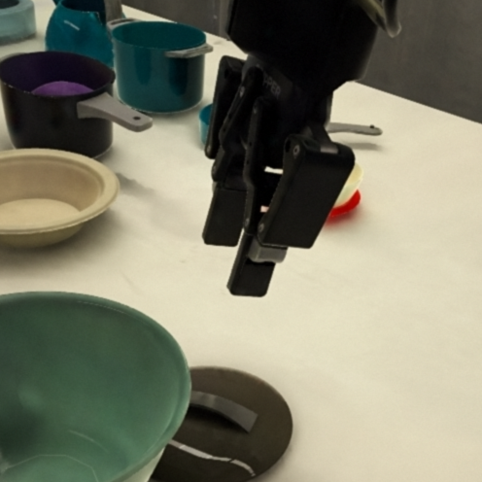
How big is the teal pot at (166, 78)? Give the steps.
Real size ~ 10.8 cm
Opposite edges: (113, 62), (205, 72)
Apparent size = sqrt((205 - 113)**2 + (72 - 62)**2) = 93 px
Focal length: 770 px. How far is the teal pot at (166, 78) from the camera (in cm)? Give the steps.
Depth = focal length * real size / apparent size = 770 * 10.8 / 93 = 89.4 cm
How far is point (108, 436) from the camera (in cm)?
47.1
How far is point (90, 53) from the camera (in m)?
1.03
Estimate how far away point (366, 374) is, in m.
0.56
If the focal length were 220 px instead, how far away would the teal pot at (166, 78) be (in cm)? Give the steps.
Depth = focal length * real size / apparent size = 220 * 10.8 / 93 = 25.5 cm
